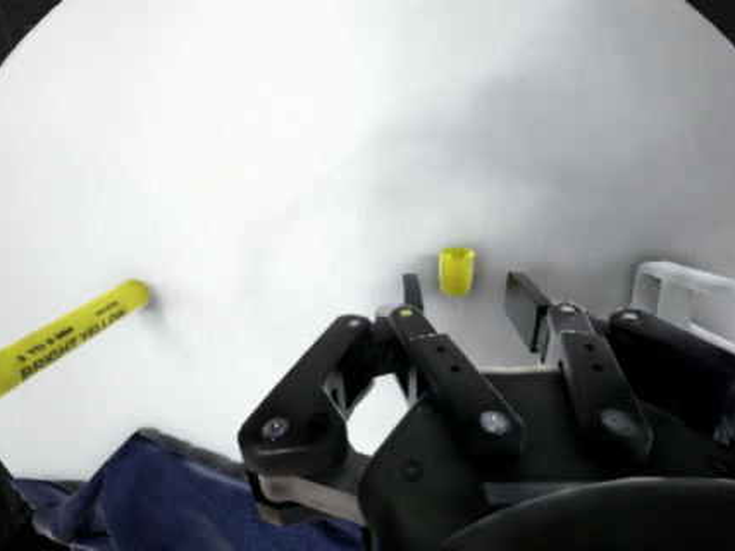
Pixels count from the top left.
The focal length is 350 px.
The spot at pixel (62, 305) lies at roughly 0.23m from the camera.
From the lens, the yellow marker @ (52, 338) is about 0.17m away.
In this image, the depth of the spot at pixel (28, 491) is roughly 0.30m.
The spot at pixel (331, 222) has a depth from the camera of 0.20m.
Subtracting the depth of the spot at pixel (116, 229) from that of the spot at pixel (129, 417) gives 0.06m.
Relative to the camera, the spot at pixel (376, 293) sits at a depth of 0.21m.
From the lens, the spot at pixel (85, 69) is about 0.18m away.
